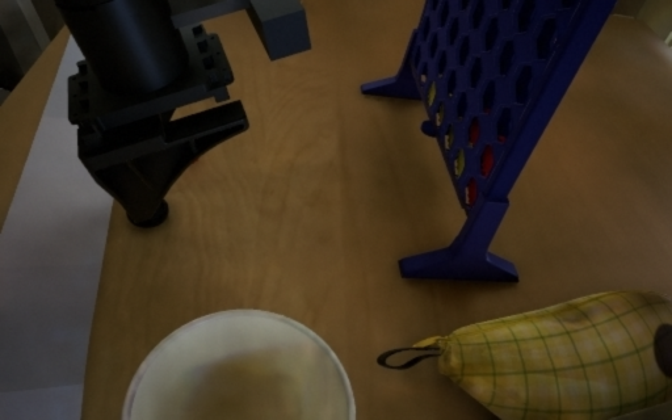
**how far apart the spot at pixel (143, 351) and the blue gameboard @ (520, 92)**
0.303 meters.

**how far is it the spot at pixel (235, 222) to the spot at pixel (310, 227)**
0.061 meters.

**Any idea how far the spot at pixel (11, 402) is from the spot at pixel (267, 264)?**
0.179 meters.

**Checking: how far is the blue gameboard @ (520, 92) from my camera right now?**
0.352 meters.

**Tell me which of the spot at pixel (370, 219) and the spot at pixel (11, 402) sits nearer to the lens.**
The spot at pixel (11, 402).

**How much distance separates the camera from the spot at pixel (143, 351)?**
0.325 meters.

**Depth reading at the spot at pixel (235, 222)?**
0.416 meters.

